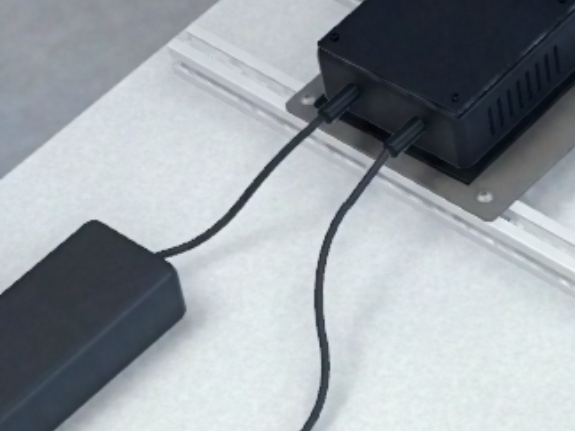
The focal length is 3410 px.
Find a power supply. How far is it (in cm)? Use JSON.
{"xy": [75, 314], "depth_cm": 153.2}
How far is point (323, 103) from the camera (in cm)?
162.0
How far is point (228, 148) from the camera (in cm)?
164.4
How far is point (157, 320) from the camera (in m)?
1.552
